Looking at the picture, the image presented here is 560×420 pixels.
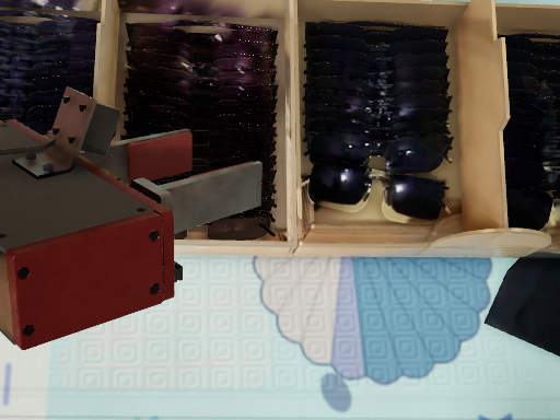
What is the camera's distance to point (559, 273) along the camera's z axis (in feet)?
2.622

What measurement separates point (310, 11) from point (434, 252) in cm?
24.9

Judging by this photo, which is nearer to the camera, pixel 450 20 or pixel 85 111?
pixel 85 111

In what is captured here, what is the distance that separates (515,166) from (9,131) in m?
0.473

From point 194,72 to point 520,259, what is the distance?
337 mm

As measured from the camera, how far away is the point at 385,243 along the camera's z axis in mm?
746

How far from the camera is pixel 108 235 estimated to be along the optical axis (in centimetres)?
36.1

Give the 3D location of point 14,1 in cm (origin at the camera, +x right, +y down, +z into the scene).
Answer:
(-24.0, -18.8, 80.0)

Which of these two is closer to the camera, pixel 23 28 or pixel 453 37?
pixel 23 28

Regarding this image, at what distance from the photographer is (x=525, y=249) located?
0.768 meters

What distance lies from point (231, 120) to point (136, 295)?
40.3cm

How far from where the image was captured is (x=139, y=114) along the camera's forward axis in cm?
76.2

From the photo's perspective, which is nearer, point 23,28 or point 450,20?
point 23,28

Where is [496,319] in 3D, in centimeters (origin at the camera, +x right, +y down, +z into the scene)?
(19.1, 9.7, 78.3)

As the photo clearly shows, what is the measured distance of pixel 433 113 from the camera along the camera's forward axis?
0.789 meters

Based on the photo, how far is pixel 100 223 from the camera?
36.5 centimetres

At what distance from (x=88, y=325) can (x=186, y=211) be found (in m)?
0.091

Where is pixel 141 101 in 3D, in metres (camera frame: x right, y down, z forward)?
(-0.120, -0.094, 0.765)

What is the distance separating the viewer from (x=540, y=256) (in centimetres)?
79.7

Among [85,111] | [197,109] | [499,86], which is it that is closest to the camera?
[85,111]

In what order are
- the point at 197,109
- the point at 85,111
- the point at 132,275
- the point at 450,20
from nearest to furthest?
1. the point at 132,275
2. the point at 85,111
3. the point at 197,109
4. the point at 450,20

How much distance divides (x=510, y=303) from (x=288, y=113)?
10.24 inches

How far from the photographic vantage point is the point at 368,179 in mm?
780
